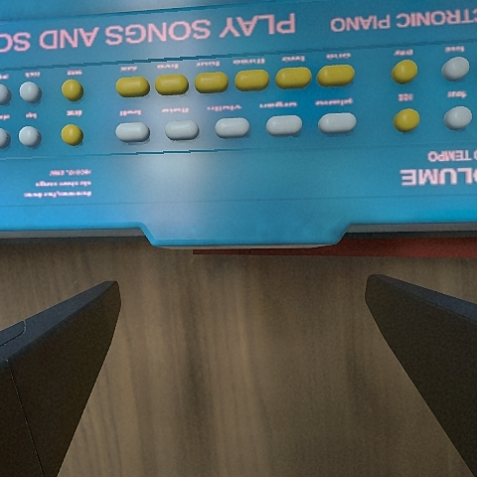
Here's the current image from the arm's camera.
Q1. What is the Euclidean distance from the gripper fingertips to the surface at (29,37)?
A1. Approx. 114mm

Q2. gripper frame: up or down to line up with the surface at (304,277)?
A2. Down

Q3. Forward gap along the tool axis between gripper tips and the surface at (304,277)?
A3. Approx. 67mm

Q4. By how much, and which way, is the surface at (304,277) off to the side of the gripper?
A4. 45mm to the right

